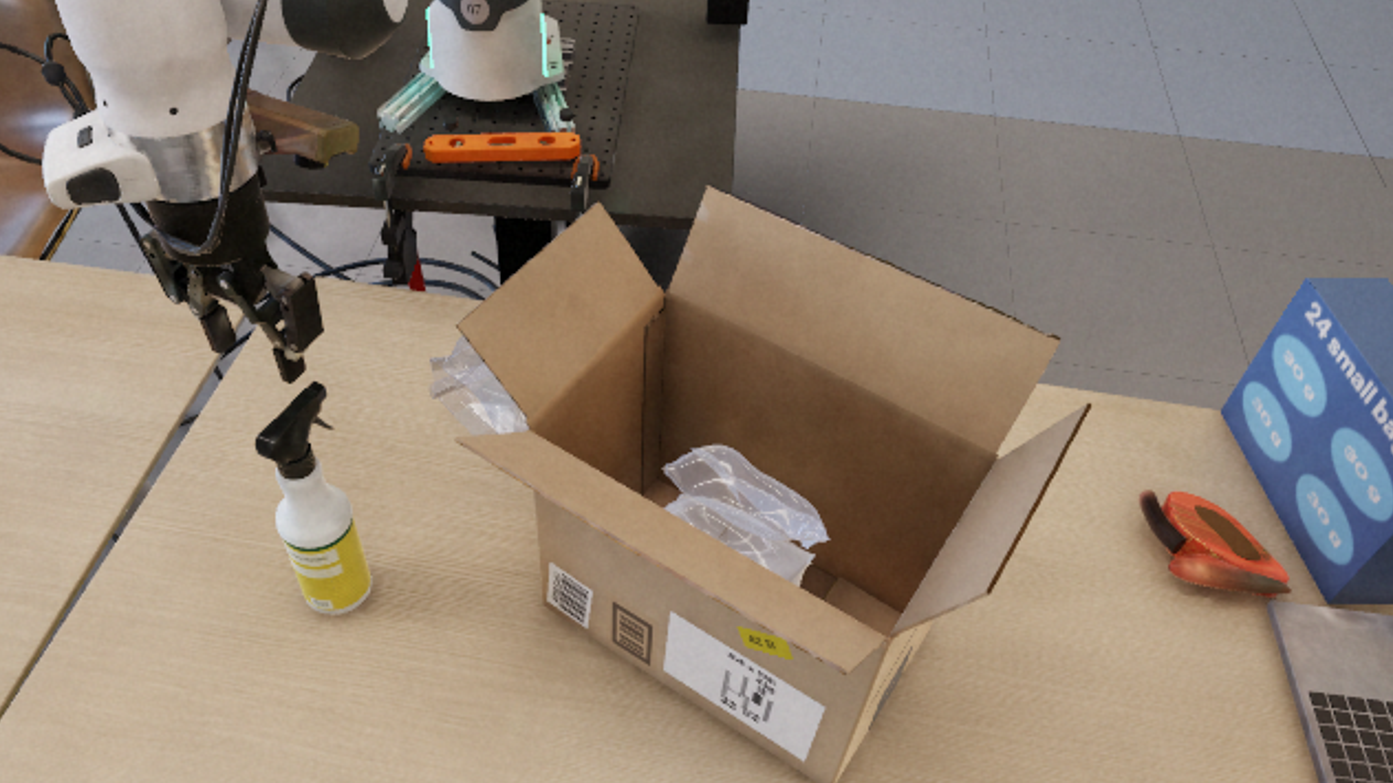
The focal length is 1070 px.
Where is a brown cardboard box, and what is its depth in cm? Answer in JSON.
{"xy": [818, 345], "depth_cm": 91.3}
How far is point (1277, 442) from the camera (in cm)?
115.9
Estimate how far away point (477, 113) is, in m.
1.401
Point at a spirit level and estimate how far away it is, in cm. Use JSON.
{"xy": [488, 148], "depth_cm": 131.0}
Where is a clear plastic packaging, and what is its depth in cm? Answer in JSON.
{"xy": [761, 506], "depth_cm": 101.4}
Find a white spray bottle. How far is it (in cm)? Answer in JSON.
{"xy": [331, 576], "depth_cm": 101.0}
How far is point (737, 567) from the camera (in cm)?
75.7
